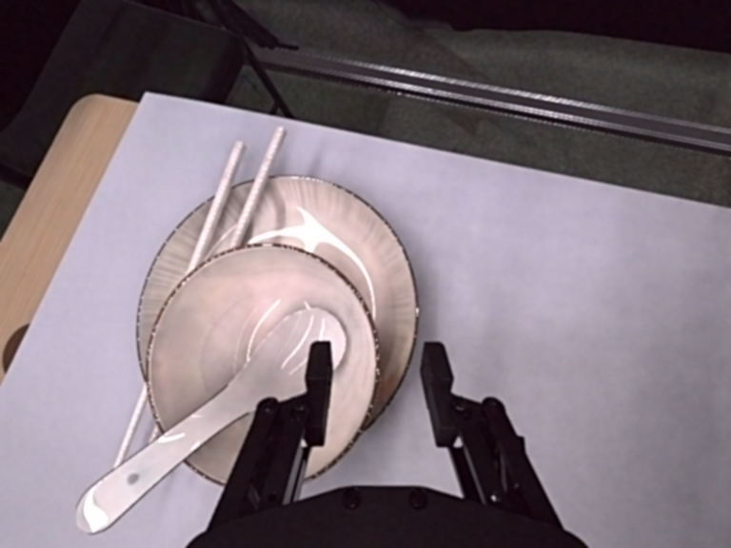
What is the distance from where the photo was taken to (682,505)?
0.577 ft

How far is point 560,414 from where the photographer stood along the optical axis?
19.3 cm

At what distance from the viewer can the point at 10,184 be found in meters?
0.372

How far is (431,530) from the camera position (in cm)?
7.1

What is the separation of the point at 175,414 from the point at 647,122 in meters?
1.162

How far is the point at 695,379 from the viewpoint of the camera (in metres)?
0.188

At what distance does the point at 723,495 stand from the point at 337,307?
0.239 m

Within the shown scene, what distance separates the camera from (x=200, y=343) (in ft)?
0.604

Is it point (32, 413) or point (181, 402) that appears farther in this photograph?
point (32, 413)

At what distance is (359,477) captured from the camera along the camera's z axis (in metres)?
0.199

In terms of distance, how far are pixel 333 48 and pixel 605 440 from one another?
1223 mm

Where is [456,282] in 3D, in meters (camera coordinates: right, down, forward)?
(0.062, 0.006, 0.217)

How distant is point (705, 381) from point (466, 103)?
3.023ft

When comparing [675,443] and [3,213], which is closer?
[675,443]

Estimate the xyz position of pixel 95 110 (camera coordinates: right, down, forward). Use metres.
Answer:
(-0.272, -0.164, 0.318)

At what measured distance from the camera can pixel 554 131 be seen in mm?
881

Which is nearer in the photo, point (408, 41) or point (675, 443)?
point (675, 443)
